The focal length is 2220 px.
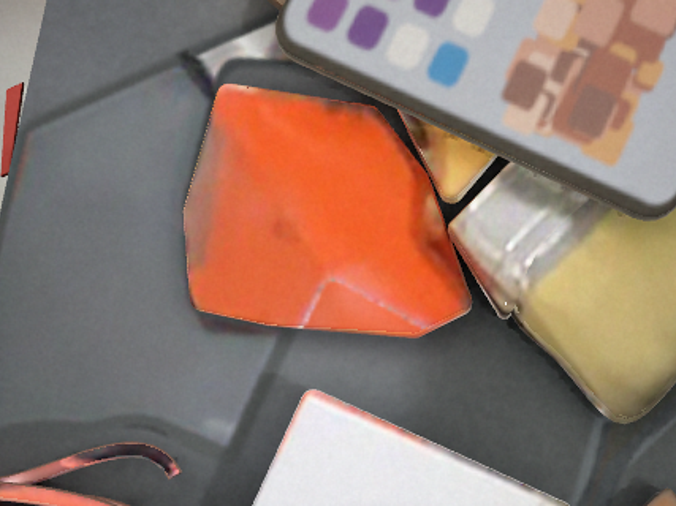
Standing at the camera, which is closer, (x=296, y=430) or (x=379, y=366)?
(x=296, y=430)

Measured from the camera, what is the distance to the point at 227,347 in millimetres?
715

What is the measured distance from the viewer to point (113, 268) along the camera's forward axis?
721 mm

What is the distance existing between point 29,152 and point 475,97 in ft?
0.492

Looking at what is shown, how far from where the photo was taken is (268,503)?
0.664 metres

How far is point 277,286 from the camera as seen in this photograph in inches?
27.99

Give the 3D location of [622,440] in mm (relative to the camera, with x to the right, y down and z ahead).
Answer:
(91, 60, 706)

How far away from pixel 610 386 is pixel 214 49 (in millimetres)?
171

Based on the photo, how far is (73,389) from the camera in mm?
715

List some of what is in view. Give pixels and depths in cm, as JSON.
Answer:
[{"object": "flat orange polygon", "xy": [296, 188], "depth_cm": 71.4}]

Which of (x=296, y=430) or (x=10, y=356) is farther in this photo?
(x=10, y=356)

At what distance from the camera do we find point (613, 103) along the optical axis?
0.686m

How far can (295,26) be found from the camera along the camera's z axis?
2.277 ft

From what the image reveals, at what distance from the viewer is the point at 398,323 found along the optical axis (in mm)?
705

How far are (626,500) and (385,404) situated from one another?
82 millimetres

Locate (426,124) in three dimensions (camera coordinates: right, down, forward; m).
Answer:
(0.028, -0.041, 0.709)

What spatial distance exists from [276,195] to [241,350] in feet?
0.168
